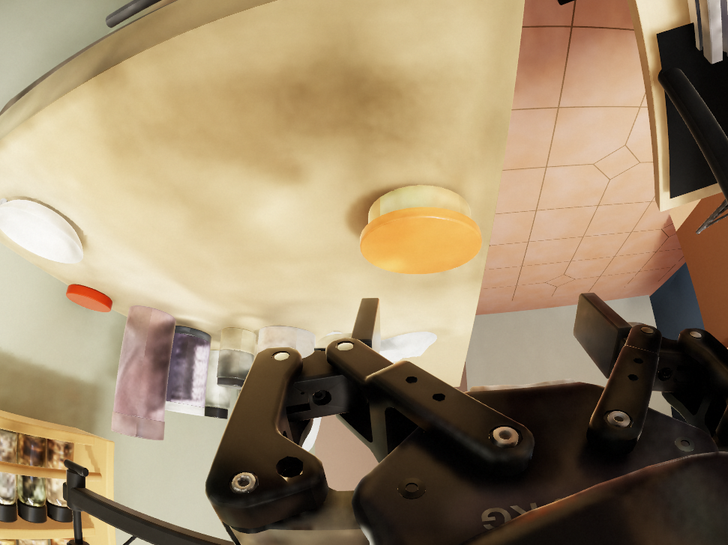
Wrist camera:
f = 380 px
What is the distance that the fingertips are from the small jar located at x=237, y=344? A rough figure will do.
About 44 cm.
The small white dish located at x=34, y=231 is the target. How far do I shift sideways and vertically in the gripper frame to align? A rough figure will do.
39 cm to the left, then 2 cm up.
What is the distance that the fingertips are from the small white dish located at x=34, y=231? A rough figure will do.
About 40 cm.
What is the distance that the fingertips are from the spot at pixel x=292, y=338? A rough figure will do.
About 38 cm.
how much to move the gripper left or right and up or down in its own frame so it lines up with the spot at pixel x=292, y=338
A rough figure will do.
19 cm to the left, then 18 cm down.
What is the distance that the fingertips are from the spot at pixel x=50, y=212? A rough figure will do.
About 33 cm.
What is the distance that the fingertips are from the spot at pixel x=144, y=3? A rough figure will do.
About 26 cm.
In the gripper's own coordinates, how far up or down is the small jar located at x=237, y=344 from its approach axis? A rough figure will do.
19 cm down.
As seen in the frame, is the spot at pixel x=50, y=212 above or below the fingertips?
Above.
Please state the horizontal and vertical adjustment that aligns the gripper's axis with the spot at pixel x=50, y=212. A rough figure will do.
32 cm to the left, then 4 cm up.
